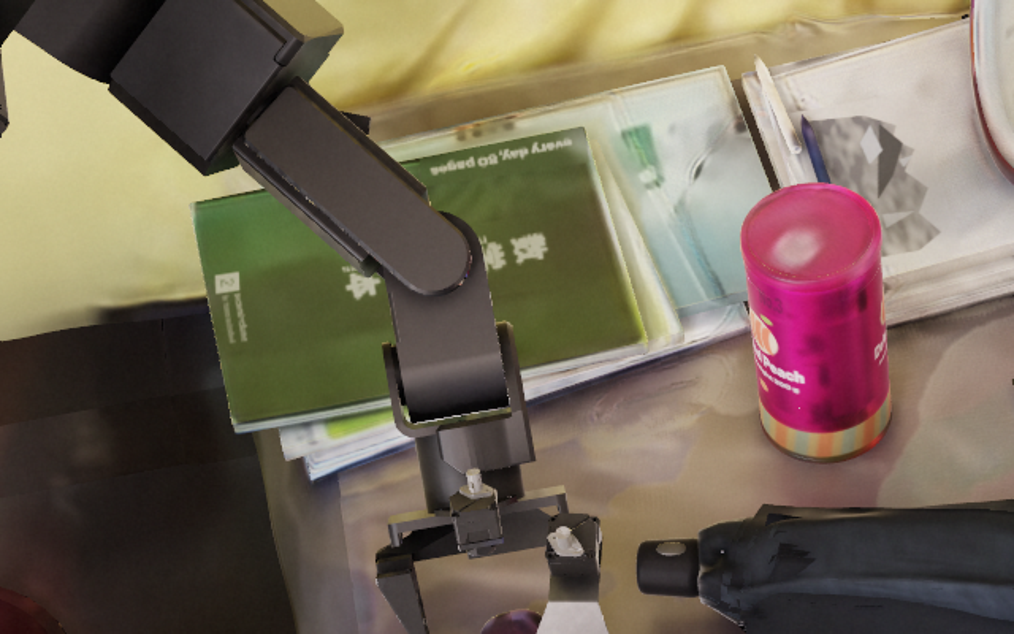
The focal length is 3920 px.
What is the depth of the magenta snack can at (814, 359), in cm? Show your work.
True size ≈ 7.7 cm
Edge pixels: (756, 364), (887, 354)
Size in the image = sqrt((887 - 756)^2 + (364 - 354)^2) = 131 px
Distance from the camera = focal length * true size / size in the image = 3920 * 7.7 / 131 = 230.4 cm
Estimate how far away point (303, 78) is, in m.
2.266
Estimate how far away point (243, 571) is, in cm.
295.7
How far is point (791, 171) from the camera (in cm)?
247.0
